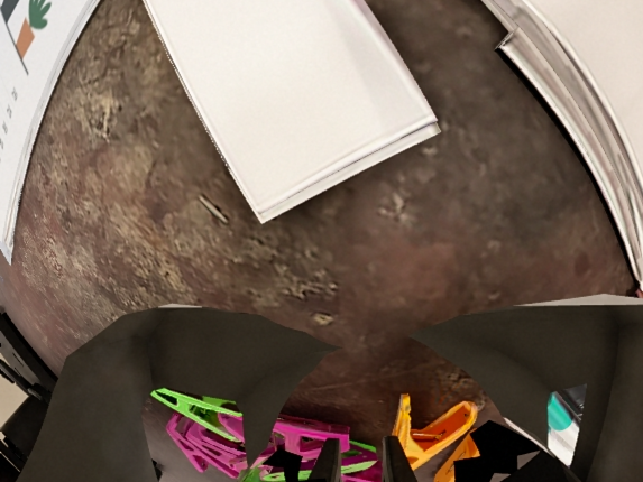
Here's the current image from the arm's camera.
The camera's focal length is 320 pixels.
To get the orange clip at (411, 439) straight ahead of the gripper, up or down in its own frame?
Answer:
In the gripper's frame, pointing straight at the orange clip at (411, 439) requires the gripper to move down.
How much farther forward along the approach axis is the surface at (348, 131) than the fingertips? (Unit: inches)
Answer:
Estimated 0.5 inches.
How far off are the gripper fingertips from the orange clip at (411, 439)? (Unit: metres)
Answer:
The fingertips are 0.032 metres from the orange clip at (411, 439).
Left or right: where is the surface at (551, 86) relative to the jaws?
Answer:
The answer is right.
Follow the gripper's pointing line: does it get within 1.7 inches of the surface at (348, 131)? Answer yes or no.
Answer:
No
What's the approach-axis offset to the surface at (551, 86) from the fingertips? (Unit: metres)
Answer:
Something like 0.010 metres.
